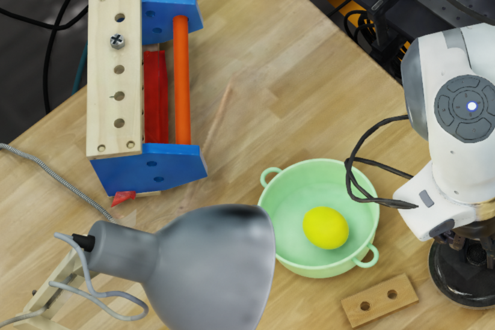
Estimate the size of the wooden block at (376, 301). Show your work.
True span ≈ 8.9 cm
Opposite edges: (345, 315), (412, 287)
Apparent span = √((412 - 345)² + (315 - 287)²) = 73 px
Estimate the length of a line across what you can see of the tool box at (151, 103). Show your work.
True span ≈ 13.6 cm
Opposite edges: (86, 103), (190, 103)
Apparent span = 190 - 86 = 104 px
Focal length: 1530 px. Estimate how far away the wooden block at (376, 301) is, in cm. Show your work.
Depth = focal length × true span / apparent span = 1530 × 8.9 / 73 = 186.5 cm
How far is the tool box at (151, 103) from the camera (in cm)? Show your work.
Depth = focal length × true span / apparent span = 1530 × 13.6 / 104 = 200.1 cm
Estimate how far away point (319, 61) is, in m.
2.066
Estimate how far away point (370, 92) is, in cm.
203.1
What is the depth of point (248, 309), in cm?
143.0
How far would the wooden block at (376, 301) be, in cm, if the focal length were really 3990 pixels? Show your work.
Depth = focal length × true span / apparent span = 3990 × 8.9 / 73 = 486.5 cm
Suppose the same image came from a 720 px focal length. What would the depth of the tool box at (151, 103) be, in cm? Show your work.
Depth = focal length × true span / apparent span = 720 × 13.6 / 104 = 94.2 cm
